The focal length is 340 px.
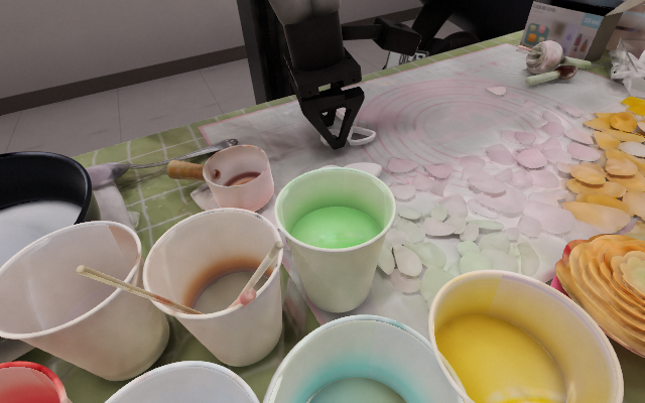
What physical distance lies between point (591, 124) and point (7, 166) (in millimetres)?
645

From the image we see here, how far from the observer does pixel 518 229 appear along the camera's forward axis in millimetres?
315

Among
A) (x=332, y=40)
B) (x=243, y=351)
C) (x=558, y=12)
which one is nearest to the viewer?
(x=243, y=351)

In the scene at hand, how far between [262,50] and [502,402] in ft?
2.36

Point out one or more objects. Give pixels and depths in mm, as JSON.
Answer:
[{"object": "white silicone mat", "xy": [269, 127], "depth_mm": 474}, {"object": "paper cup", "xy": [327, 204], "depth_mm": 266}, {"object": "flat sheet", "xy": [458, 99], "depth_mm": 509}, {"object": "thin wooden skewer", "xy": [82, 268], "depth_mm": 110}]

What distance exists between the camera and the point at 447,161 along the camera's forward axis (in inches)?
15.68

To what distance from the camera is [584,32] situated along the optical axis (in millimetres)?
562

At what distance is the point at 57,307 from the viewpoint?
226 millimetres

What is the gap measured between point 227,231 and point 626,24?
75.5cm

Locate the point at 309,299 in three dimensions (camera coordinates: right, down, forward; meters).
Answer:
(-0.010, 0.078, 0.273)

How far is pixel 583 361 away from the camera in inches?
6.33

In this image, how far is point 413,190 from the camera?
356 mm

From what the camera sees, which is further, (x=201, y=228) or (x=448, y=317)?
(x=201, y=228)

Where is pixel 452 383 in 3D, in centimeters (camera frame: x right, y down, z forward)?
(5.3, 7.5, 14.1)

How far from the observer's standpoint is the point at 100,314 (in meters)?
0.18

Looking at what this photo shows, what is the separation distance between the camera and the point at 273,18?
688mm

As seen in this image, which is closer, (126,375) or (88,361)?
(88,361)

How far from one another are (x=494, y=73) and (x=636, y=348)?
0.49 m
